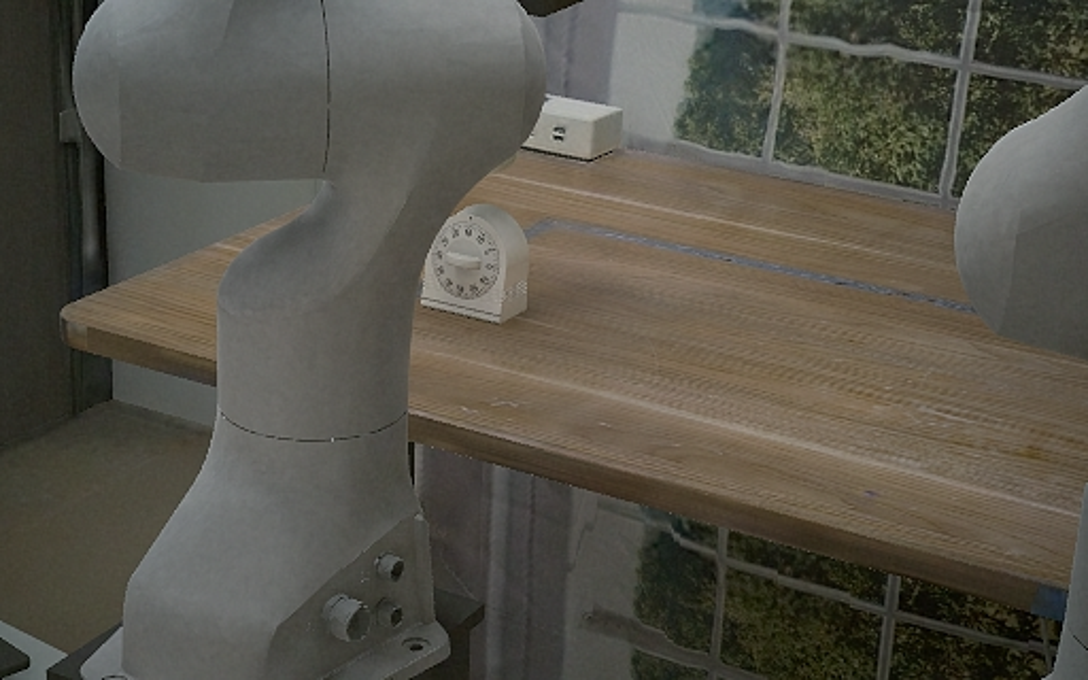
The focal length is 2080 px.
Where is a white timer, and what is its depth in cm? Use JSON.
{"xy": [472, 245], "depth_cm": 173.1}
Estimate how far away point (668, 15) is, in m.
2.22
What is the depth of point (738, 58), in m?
2.19
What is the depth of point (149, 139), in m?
1.08
